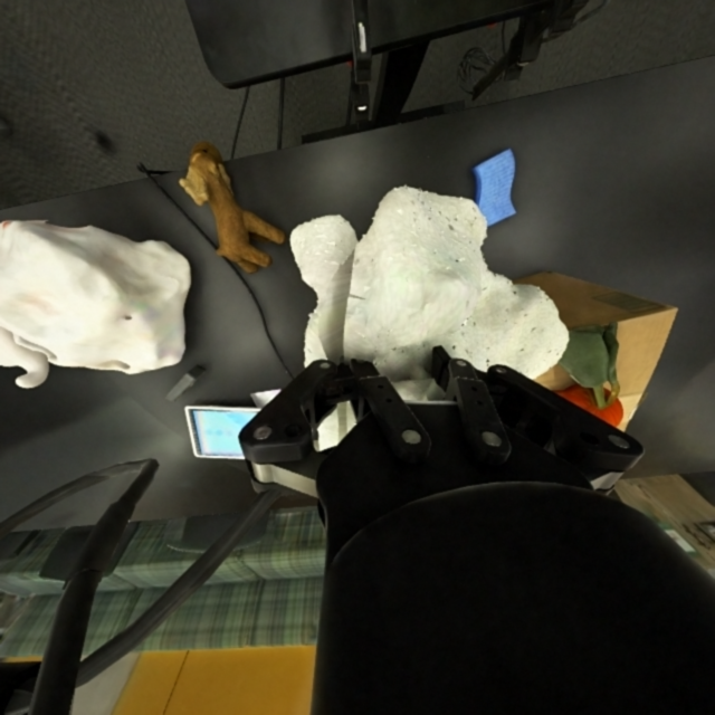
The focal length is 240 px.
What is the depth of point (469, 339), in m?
0.158
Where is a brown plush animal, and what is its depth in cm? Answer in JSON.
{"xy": [210, 174], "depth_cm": 40.4}
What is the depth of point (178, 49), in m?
0.852
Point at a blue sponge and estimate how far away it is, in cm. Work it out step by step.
Pixel: (496, 206)
Opposite edges: (476, 190), (511, 186)
Apparent span = √((511 − 476)² + (190 − 186)²) = 35 px
Physical span ≈ 6.4 cm
Depth = focal length × physical span ÷ apparent span = 240 × 6.4 ÷ 35 = 43.9 cm
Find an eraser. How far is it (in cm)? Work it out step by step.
Pixel: (183, 382)
Opposite edges: (169, 399), (200, 366)
Apparent span = √((200 − 169)² + (399 − 366)²) = 45 px
Physical span ≈ 13.3 cm
Depth = focal length × physical span ÷ apparent span = 240 × 13.3 ÷ 45 = 70.9 cm
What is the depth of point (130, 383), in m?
0.720
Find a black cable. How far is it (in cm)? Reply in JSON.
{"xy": [163, 191], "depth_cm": 45.7}
